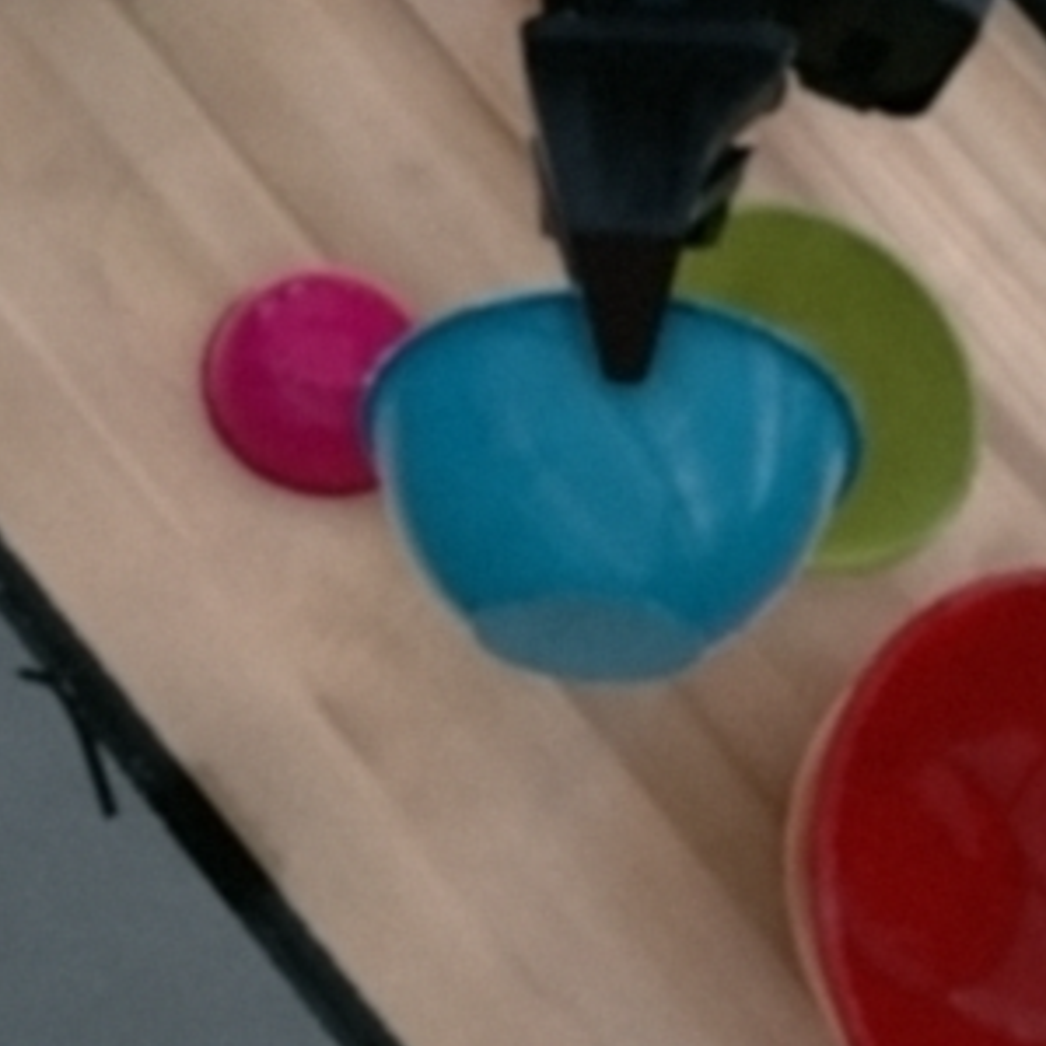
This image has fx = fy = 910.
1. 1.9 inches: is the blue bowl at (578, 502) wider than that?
yes
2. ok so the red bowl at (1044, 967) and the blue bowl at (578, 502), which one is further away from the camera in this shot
The red bowl, I'd say.
